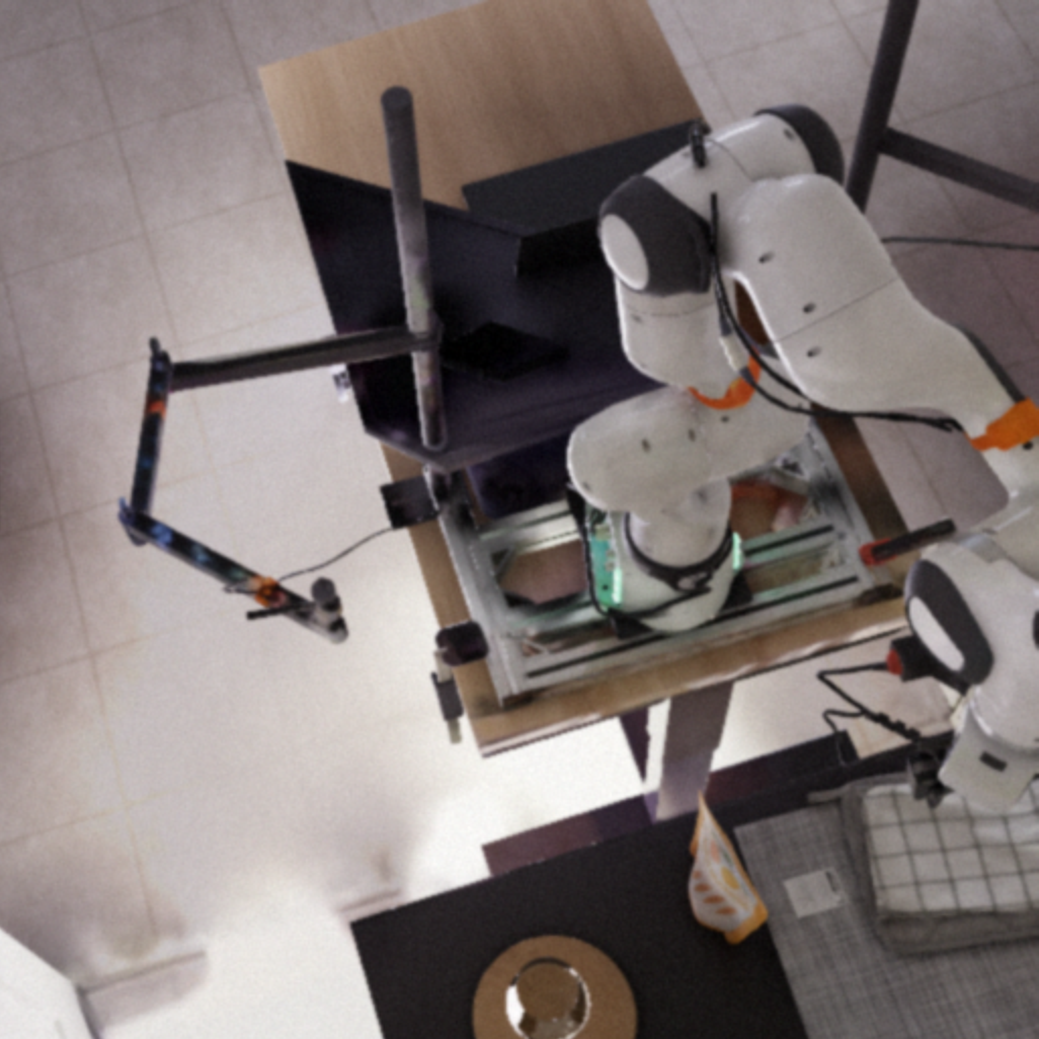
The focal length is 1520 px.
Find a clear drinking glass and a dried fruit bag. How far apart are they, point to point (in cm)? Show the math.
Clear drinking glass: pixel (537, 995), depth: about 171.5 cm
Dried fruit bag: pixel (724, 898), depth: about 168.1 cm
Gap across the image: about 23.3 cm
Depth gap = 171.5 - 168.1 = 3.4 cm
Distance = sqrt(gap across the image^2 + depth gap^2) = sqrt(23.3^2 + 3.4^2) = 23.5 cm
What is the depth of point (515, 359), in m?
1.904
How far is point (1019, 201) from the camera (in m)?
1.614
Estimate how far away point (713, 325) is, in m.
1.429
